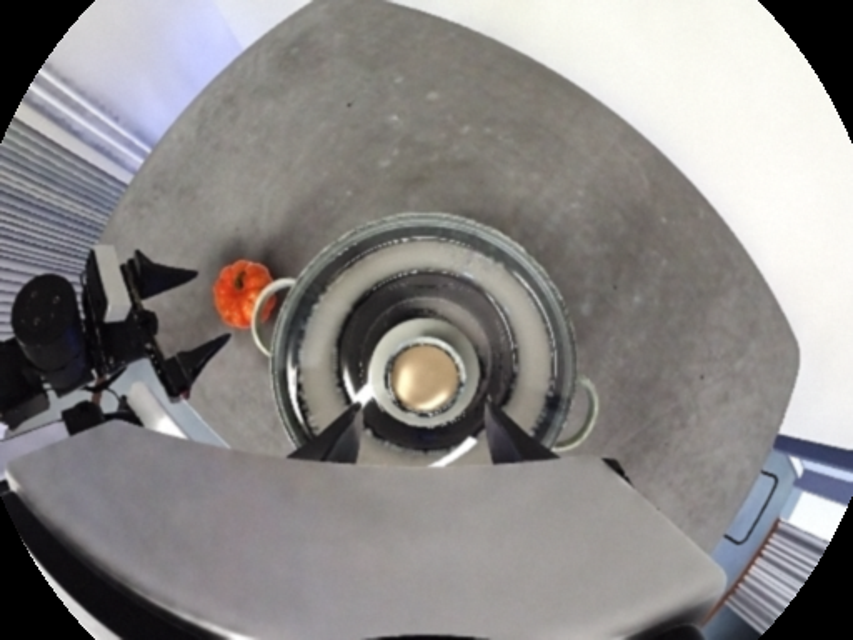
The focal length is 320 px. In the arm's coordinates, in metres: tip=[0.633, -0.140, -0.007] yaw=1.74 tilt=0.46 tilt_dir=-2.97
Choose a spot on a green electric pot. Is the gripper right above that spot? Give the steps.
Green electric pot: pixel (257, 314)
Where the gripper would land: (422, 406)
Gap right in the image ≈ -0.142 m
Gap up in the image ≈ 0.056 m
Image right, in the arm's axes = (cos(yaw), sin(yaw)) = (cos(1.74), sin(1.74)) = (-0.168, 0.986)
Image up, in the arm's axes = (-sin(yaw), cos(yaw)) = (-0.986, -0.168)
Move = gap right × image right + gap up × image up = -0.142 × (-0.168, 0.986) + 0.056 × (-0.986, -0.168) = (-0.031, -0.149) m
Goal = tip + move = (0.633, -0.140) + (-0.031, -0.149) = (0.602, -0.289) m
Length of the move = √((-0.031)² + (-0.149)²) = 0.152 m
Lined up (within 0.02 m)? 0.152 ≥ 0.02, so no
